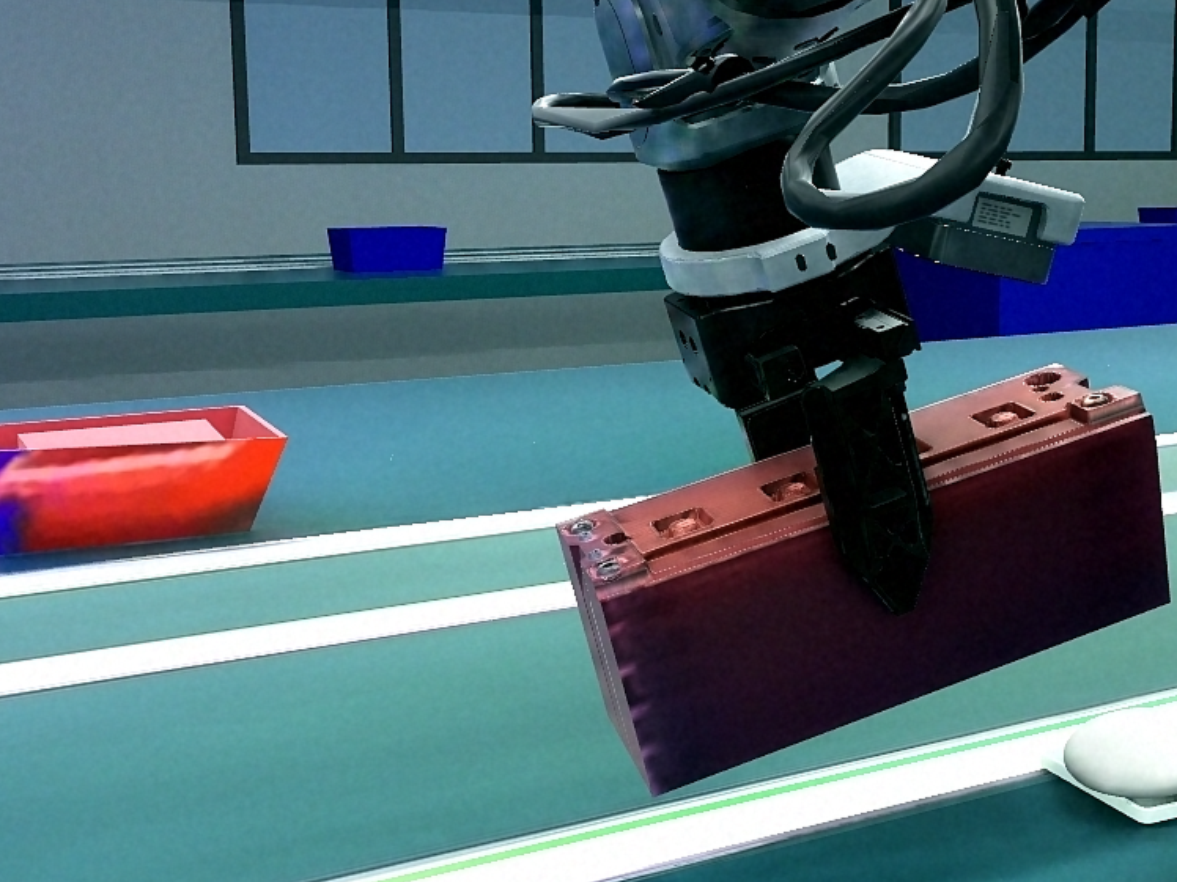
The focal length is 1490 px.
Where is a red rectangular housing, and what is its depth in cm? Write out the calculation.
Pixel: (1067, 527)
Edges: (593, 663), (1159, 483)
Apparent size = sqrt((1159 - 593)**2 + (663 - 483)**2) = 594 px
True size ~ 18.0 cm
Distance = focal length * true size / apparent size = 1490 * 18.0 / 594 = 45.2 cm
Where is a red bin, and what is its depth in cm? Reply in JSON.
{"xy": [211, 483], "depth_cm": 86.2}
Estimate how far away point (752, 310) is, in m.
0.410
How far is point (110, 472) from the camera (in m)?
0.836
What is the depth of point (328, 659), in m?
0.661
